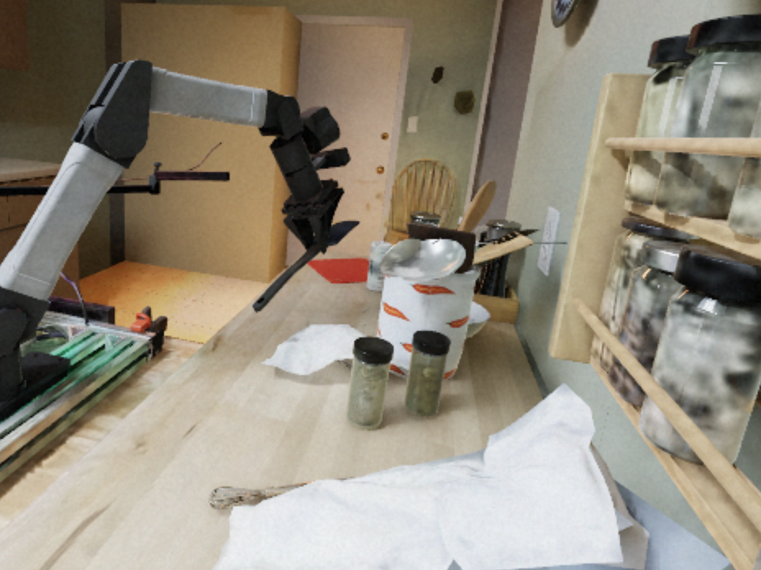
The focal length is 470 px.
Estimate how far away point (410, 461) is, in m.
0.536
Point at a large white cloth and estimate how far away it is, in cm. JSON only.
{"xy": [551, 469], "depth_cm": 28.1}
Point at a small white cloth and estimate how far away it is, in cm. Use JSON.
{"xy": [315, 354], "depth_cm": 69.3}
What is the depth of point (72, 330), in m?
0.823
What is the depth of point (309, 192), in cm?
80.0
